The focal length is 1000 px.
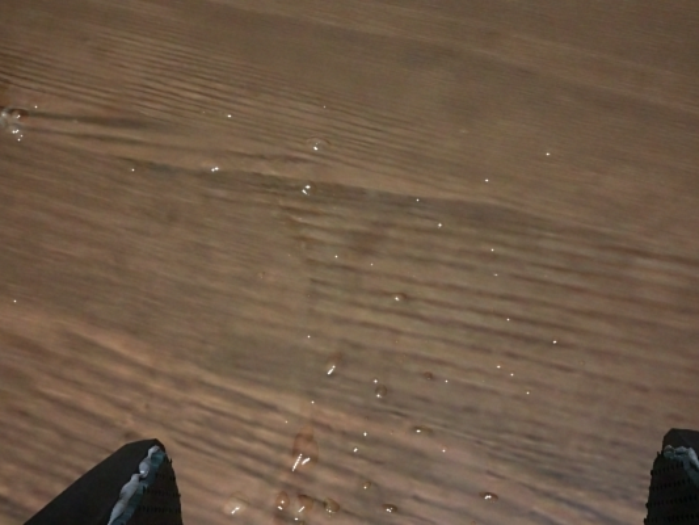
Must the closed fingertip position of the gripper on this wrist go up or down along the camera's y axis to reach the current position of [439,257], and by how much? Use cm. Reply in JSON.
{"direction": "up", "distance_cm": 2.5}

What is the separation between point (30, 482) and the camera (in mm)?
338

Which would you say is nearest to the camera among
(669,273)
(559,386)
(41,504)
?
(41,504)

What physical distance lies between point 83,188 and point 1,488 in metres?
0.14

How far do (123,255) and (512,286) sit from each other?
0.16m

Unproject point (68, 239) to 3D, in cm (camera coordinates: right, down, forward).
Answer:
(-11.3, -0.9, 40.7)

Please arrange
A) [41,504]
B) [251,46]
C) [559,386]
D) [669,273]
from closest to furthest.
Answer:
[41,504], [559,386], [669,273], [251,46]

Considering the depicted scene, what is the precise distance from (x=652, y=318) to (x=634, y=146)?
0.322 feet

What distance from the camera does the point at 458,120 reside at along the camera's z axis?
461mm

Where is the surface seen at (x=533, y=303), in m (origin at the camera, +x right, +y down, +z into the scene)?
(0.072, 0.016, 0.394)

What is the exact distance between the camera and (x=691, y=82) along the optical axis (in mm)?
485

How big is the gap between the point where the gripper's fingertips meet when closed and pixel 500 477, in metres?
0.25

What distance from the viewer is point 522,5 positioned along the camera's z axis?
1.705 ft

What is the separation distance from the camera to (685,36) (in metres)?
0.51

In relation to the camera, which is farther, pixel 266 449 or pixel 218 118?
pixel 218 118

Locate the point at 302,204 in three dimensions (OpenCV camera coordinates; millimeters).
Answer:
(-20, -25, 424)

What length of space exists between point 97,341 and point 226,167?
4.01 inches

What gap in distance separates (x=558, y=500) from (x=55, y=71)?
0.30 m

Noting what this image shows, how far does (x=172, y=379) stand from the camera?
366 millimetres

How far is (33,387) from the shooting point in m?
0.36

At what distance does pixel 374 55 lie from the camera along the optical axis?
1.605 feet

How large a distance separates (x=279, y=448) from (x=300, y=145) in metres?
0.15

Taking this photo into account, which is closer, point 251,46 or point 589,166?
point 589,166

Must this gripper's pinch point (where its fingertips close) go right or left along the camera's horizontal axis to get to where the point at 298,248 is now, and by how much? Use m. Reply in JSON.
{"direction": "left", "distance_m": 0.027}

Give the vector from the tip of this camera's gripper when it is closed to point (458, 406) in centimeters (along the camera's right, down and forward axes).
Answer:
(3.3, 2.9, 26.2)

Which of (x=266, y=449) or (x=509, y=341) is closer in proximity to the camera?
(x=266, y=449)

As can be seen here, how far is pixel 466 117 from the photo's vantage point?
46.3cm
